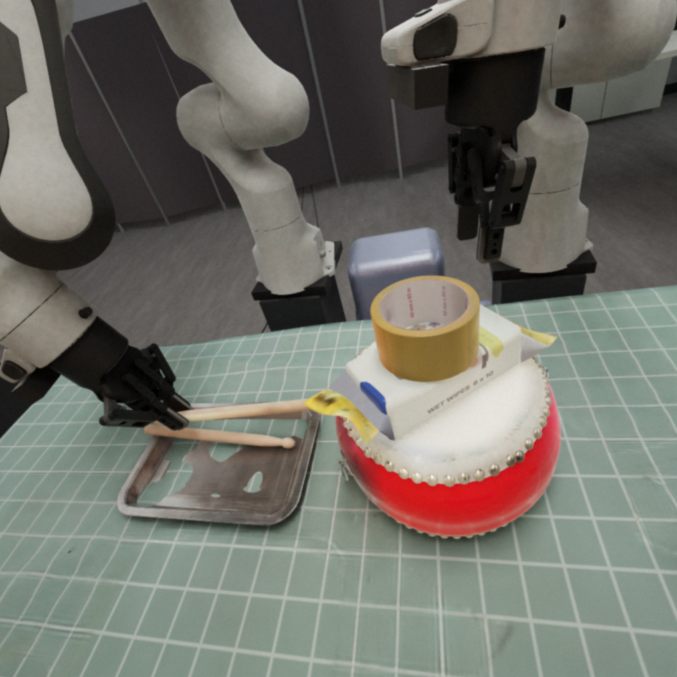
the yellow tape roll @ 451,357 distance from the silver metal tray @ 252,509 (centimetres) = 32
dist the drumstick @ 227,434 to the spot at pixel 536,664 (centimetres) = 42
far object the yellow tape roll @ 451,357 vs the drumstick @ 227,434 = drumstick
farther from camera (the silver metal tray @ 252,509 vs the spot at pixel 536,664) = silver metal tray @ 252,509
